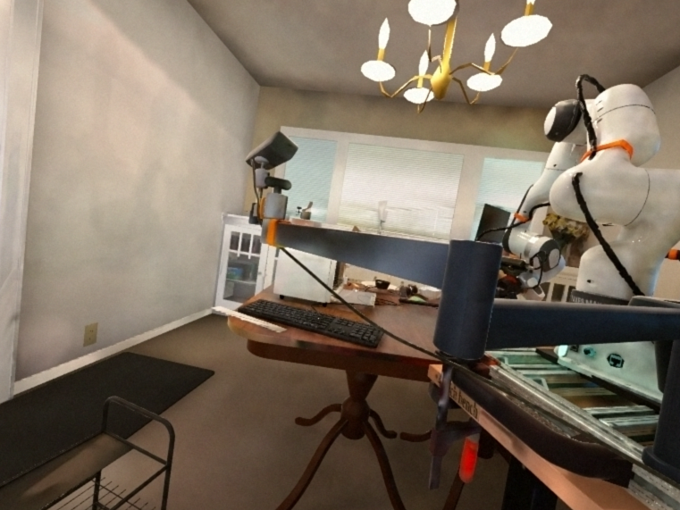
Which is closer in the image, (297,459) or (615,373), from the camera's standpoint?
(615,373)

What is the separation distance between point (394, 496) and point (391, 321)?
27.19 inches

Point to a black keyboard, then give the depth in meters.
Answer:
[289, 317], 0.884 meters

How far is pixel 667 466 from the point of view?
0.266 m

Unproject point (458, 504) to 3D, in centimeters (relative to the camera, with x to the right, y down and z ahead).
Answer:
(51.6, 108.1, 123.5)

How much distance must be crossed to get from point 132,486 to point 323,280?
1.081m

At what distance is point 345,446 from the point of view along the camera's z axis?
4.866 feet

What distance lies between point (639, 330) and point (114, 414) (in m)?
1.989

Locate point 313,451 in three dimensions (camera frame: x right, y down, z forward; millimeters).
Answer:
(-129, 969, 1419)

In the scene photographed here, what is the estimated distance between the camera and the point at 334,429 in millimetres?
1217

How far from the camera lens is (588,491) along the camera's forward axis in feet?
0.981

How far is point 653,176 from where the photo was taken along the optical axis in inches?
19.22

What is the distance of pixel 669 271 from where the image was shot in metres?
1.826

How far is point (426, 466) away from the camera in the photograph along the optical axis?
1.420m

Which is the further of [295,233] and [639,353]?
[639,353]

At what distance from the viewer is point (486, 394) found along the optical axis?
1.315ft

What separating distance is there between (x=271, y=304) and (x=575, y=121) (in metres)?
1.005

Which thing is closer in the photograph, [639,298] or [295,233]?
[295,233]
